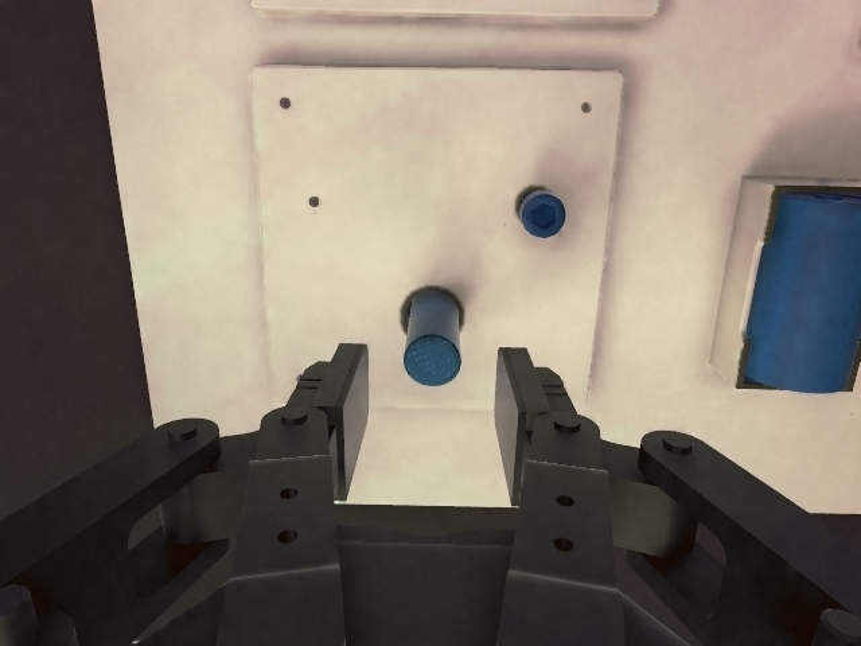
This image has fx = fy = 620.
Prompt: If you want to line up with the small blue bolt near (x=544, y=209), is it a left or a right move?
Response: right

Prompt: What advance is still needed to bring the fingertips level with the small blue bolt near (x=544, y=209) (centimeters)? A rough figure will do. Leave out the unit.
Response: 4

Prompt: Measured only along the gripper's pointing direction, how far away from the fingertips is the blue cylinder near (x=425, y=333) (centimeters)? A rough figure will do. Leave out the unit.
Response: 2

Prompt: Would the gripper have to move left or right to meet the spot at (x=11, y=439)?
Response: left

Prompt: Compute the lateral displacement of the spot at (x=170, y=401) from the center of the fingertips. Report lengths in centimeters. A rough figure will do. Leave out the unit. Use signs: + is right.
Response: -10

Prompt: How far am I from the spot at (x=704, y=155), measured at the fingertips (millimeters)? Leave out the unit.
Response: 120

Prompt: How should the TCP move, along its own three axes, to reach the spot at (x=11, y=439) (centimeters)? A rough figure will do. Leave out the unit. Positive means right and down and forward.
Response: -17, 6, 7

